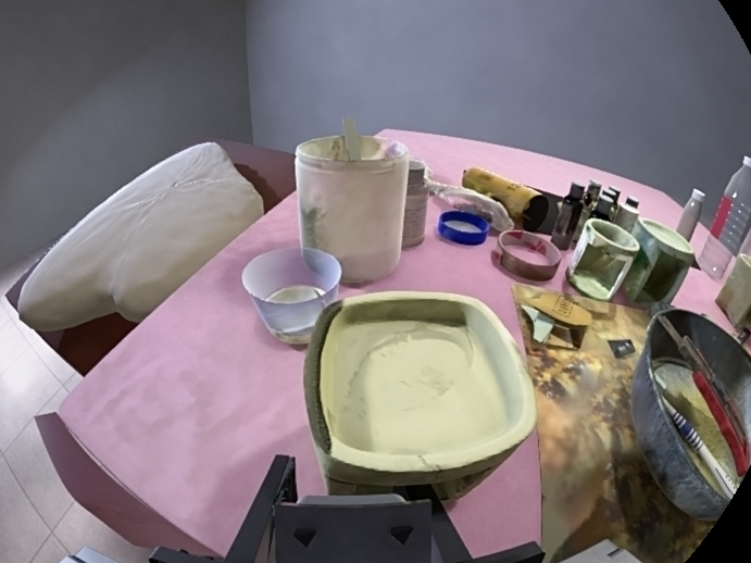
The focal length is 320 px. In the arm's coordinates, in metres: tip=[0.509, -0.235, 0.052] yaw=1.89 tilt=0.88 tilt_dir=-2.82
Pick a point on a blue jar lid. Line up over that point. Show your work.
Blue jar lid: at (473, 234)
Going straight down, the gripper lands at: (344, 496)
Gap right in the image ≈ 0.164 m
Gap up in the image ≈ 0.276 m
Image right, in the arm's axes = (cos(yaw), sin(yaw)) = (cos(1.89), sin(1.89)) = (-0.314, 0.949)
Image up, in the arm's axes = (-sin(yaw), cos(yaw)) = (-0.949, -0.314)
Move = gap right × image right + gap up × image up = 0.164 × (-0.314, 0.949) + 0.276 × (-0.949, -0.314) = (-0.313, 0.069) m
Target = tip + move = (0.509, -0.235) + (-0.313, 0.069) = (0.196, -0.166) m
Distance to move = √((-0.313)² + 0.069²) = 0.321 m
Already lined up (within 0.02 m)? 0.321 ≥ 0.02, so no
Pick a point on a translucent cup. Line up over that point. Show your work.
Translucent cup: at (287, 324)
Going straight down, the gripper lands at: (344, 496)
Gap right in the image ≈ -0.041 m
Gap up in the image ≈ 0.118 m
Image right, in the arm's axes = (cos(yaw), sin(yaw)) = (cos(1.89), sin(1.89)) = (-0.314, 0.949)
Image up, in the arm's axes = (-sin(yaw), cos(yaw)) = (-0.949, -0.314)
Move = gap right × image right + gap up × image up = -0.041 × (-0.314, 0.949) + 0.118 × (-0.949, -0.314) = (-0.099, -0.076) m
Target = tip + move = (0.509, -0.235) + (-0.099, -0.076) = (0.410, -0.311) m
Distance to move = √((-0.099)² + (-0.076)²) = 0.125 m
Already lined up (within 0.02 m)? 0.125 ≥ 0.02, so no
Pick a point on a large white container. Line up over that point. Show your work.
Large white container: at (364, 192)
Going straight down, the gripper lands at: (344, 496)
Gap right in the image ≈ 0.020 m
Gap up in the image ≈ 0.203 m
Image right, in the arm's axes = (cos(yaw), sin(yaw)) = (cos(1.89), sin(1.89)) = (-0.314, 0.949)
Image up, in the arm's axes = (-sin(yaw), cos(yaw)) = (-0.949, -0.314)
Move = gap right × image right + gap up × image up = 0.020 × (-0.314, 0.949) + 0.203 × (-0.949, -0.314) = (-0.199, -0.045) m
Target = tip + move = (0.509, -0.235) + (-0.199, -0.045) = (0.310, -0.280) m
Distance to move = √((-0.199)² + (-0.045)²) = 0.204 m
Already lined up (within 0.02 m)? 0.204 ≥ 0.02, so no
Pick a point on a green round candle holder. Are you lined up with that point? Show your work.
Green round candle holder: at (608, 244)
Going straight down, the gripper lands at: (344, 496)
Gap right in the image ≈ 0.278 m
Gap up in the image ≈ 0.167 m
Image right, in the arm's axes = (cos(yaw), sin(yaw)) = (cos(1.89), sin(1.89)) = (-0.314, 0.949)
Image up, in the arm's axes = (-sin(yaw), cos(yaw)) = (-0.949, -0.314)
Move = gap right × image right + gap up × image up = 0.278 × (-0.314, 0.949) + 0.167 × (-0.949, -0.314) = (-0.246, 0.211) m
Target = tip + move = (0.509, -0.235) + (-0.246, 0.211) = (0.263, -0.024) m
Distance to move = √((-0.246)² + 0.211²) = 0.324 m
Lined up (within 0.02 m)? 0.324 ≥ 0.02, so no
